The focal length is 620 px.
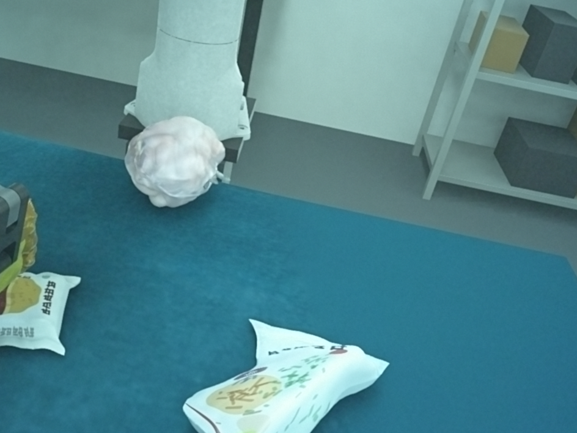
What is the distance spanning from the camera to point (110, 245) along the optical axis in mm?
646

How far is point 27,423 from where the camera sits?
449mm

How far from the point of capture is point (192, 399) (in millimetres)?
457

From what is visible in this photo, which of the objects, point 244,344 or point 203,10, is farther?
point 203,10

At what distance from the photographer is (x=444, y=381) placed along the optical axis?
57.9 centimetres

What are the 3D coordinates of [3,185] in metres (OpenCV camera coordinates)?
(-0.329, -0.036, 0.699)

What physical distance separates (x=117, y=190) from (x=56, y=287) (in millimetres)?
218

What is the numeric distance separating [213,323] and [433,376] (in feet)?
0.689

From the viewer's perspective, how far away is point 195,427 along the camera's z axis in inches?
17.90

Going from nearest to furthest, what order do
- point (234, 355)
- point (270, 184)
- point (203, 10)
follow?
1. point (234, 355)
2. point (203, 10)
3. point (270, 184)

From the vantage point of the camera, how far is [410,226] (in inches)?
31.80

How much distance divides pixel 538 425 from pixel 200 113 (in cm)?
54.3

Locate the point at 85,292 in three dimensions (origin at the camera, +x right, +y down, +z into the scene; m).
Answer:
(-0.192, 0.071, 0.579)

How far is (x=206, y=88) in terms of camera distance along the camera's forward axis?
820 millimetres

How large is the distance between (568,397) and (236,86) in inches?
21.45

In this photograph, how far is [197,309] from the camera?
23.25 inches

